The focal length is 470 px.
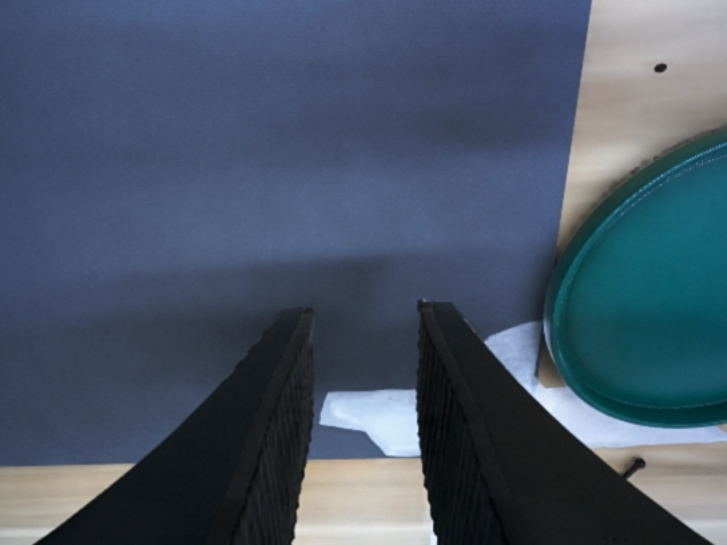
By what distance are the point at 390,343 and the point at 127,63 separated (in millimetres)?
94

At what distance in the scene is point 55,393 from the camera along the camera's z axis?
0.15 meters

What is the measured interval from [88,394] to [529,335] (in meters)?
0.14

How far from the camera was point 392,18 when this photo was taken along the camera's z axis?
0.299 feet

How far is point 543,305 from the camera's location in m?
0.13

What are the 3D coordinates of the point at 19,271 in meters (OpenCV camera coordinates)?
(-0.093, 0.000, 0.125)

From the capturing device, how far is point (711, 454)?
15.7 centimetres

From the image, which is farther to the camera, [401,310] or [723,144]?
[401,310]

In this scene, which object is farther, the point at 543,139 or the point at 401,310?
the point at 401,310

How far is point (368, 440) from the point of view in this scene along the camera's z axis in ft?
0.51

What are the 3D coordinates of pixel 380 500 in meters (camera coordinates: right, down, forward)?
(0.006, 0.086, 0.176)

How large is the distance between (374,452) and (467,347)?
0.10 meters

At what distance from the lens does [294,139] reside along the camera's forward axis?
0.10 meters

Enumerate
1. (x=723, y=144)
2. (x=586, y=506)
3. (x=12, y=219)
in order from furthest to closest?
1. (x=12, y=219)
2. (x=723, y=144)
3. (x=586, y=506)

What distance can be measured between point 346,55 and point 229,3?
0.03m

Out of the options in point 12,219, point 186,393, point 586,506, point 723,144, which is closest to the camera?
point 586,506

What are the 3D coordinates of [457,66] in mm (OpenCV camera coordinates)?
(19, -42, 95)

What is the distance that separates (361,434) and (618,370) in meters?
0.08

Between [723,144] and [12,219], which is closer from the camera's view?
[723,144]

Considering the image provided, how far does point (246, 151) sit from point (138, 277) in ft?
0.16

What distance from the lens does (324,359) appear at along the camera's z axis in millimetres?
138

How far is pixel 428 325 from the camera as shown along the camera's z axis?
0.07 meters

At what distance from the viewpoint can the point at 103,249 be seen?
120mm
